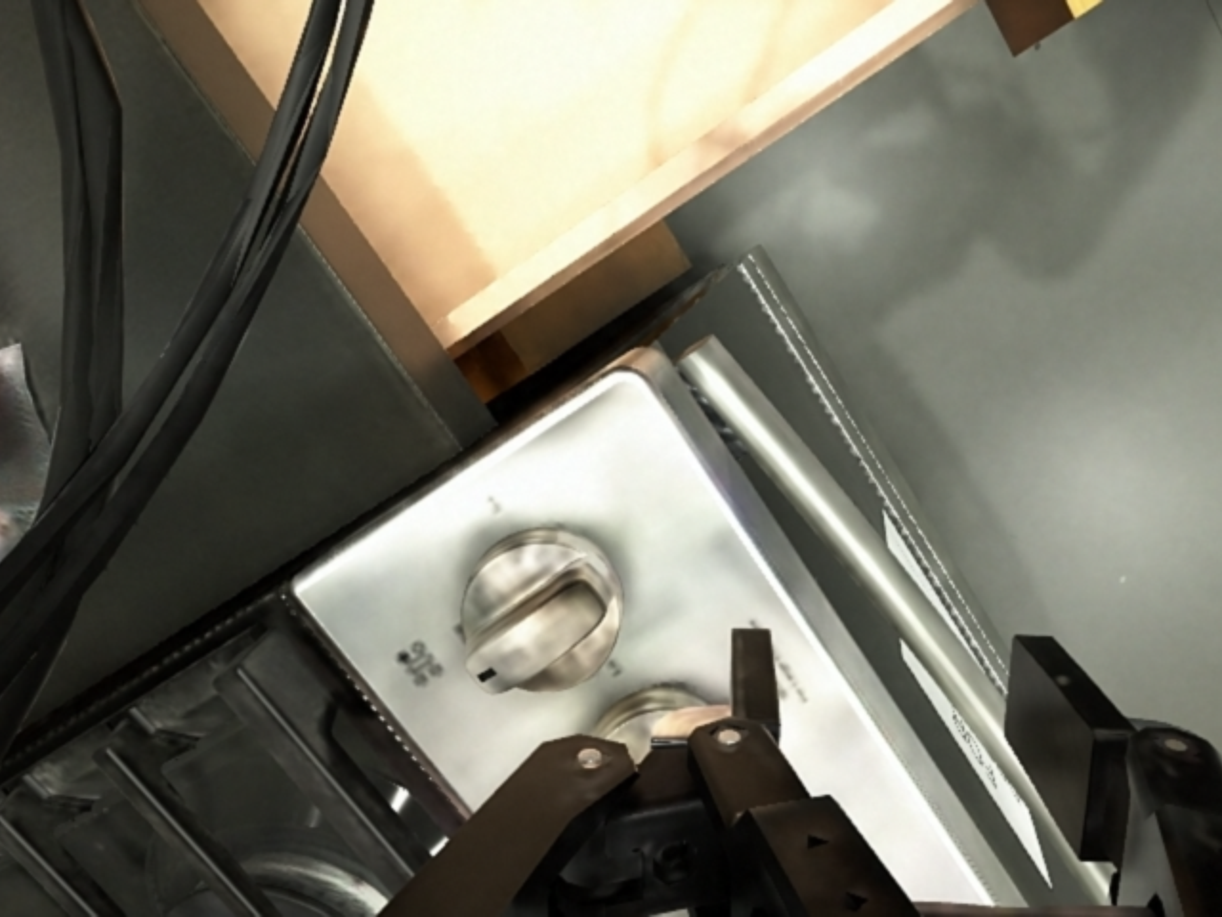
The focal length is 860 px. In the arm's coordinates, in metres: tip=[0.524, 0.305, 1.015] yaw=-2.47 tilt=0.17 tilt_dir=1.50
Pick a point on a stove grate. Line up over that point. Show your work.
Stove grate: at (117, 747)
Going straight down, the gripper lands at: (846, 243)
Offset right in the image ≈ -0.236 m
Offset up in the image ≈ -0.092 m
Image right, in the arm's axes = (cos(yaw), sin(yaw)) = (cos(-2.47), sin(-2.47)) = (-0.783, -0.622)
Image up, in the arm's axes = (-sin(yaw), cos(yaw)) = (0.622, -0.783)
Move = offset right × image right + offset up × image up = -0.236 × (-0.783, -0.622) + (-0.092) × (0.622, -0.783) = (0.128, 0.219) m
Goal = tip + move = (0.524, 0.305) + (0.128, 0.219) = (0.652, 0.524) m
Distance to move = √(0.128² + 0.219²) = 0.254 m
Lined up to begin with (within 0.02 m)? 0.254 ≥ 0.02, so no
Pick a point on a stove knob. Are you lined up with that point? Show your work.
Stove knob: at (547, 629)
Going straight down, the gripper lands at: (846, 243)
Offset right in the image ≈ -0.089 m
Offset up in the image ≈ -0.034 m
Image right, in the arm's axes = (cos(yaw), sin(yaw)) = (cos(-2.47), sin(-2.47)) = (-0.783, -0.622)
Image up, in the arm's axes = (-sin(yaw), cos(yaw)) = (0.622, -0.783)
Move = offset right × image right + offset up × image up = -0.089 × (-0.783, -0.622) + (-0.034) × (0.622, -0.783) = (0.049, 0.082) m
Goal = tip + move = (0.524, 0.305) + (0.049, 0.082) = (0.573, 0.387) m
Distance to move = √(0.049² + 0.082²) = 0.096 m
Lined up (within 0.02 m)? 0.096 ≥ 0.02, so no
